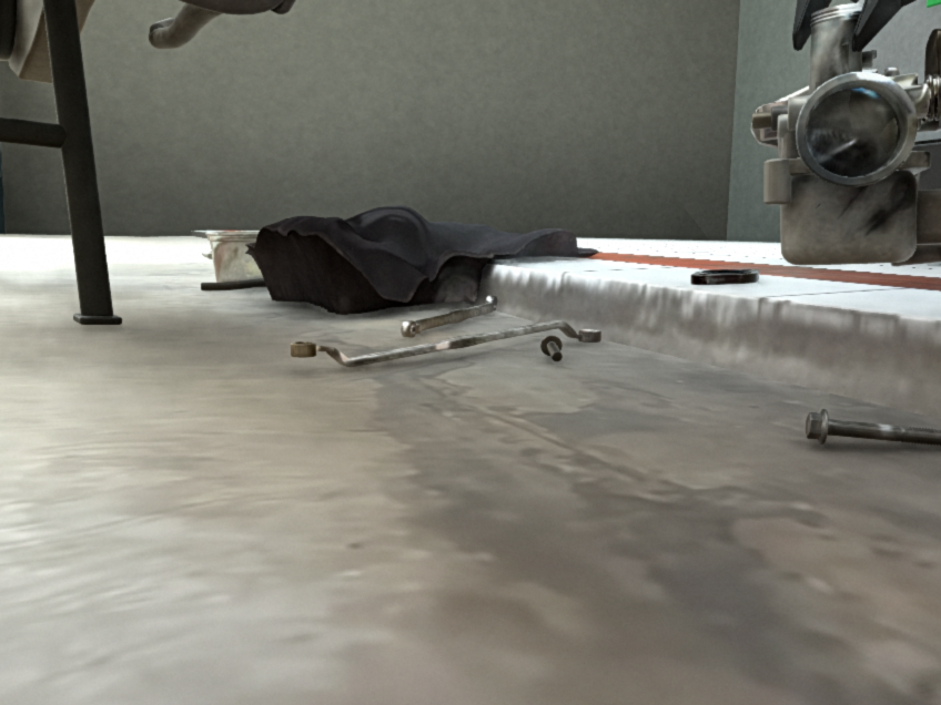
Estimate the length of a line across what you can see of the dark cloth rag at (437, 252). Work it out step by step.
Actual size ≈ 27.7 cm
Edges: (260, 272), (575, 237)
Size in the image = √((575 − 260)² + (272 − 237)²) = 317 px
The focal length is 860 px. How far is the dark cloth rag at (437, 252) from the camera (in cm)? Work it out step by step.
Depth = focal length × actual size / size in the image = 860 × 27.7 / 317 = 75.1 cm
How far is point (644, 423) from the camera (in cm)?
32.6
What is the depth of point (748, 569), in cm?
19.0
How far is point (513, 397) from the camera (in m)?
0.378
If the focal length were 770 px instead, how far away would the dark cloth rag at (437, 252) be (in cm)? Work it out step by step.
Depth = focal length × actual size / size in the image = 770 × 27.7 / 317 = 67.3 cm
